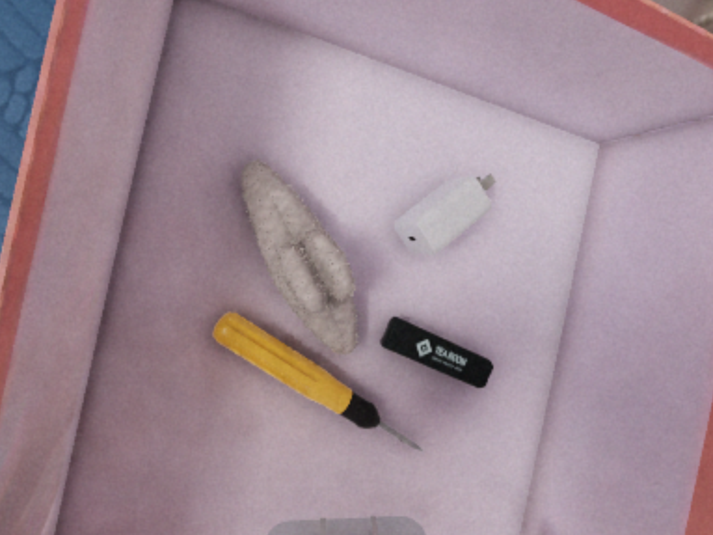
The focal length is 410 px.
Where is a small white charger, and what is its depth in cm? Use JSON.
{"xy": [434, 211], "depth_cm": 22.7}
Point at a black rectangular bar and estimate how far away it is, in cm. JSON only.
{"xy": [477, 370], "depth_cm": 26.9}
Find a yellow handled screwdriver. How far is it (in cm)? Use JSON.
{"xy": [362, 414], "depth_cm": 24.2}
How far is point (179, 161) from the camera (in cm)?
22.5
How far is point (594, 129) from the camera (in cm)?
28.8
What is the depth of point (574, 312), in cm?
30.2
